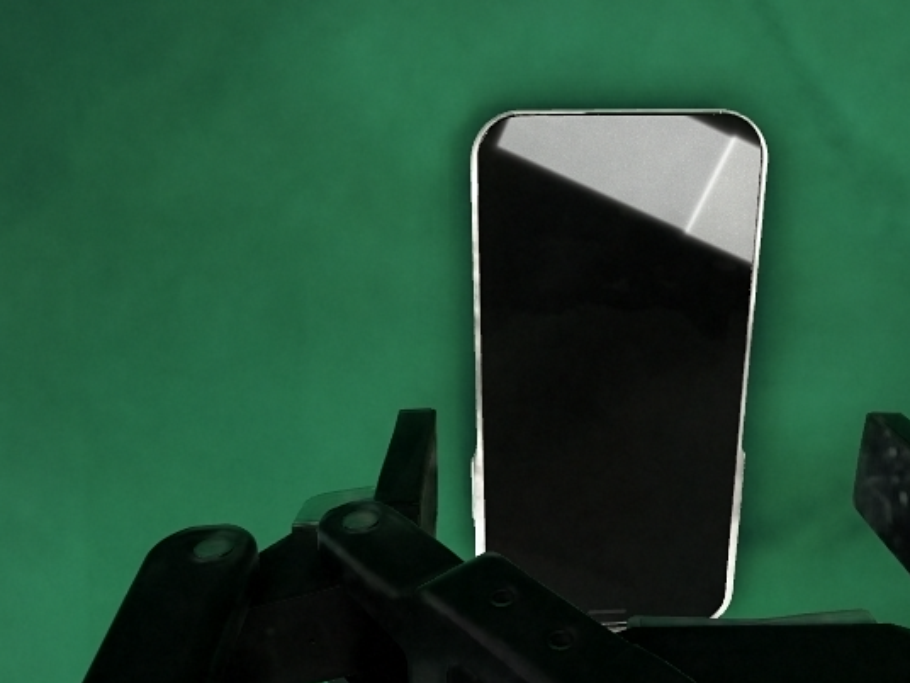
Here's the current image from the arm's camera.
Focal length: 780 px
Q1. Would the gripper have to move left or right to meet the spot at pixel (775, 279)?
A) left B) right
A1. B) right

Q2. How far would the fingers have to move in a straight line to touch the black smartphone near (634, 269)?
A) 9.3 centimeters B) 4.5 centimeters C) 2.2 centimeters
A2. B) 4.5 centimeters

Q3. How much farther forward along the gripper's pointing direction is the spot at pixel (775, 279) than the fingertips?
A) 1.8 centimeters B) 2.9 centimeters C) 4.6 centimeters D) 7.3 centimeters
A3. C) 4.6 centimeters

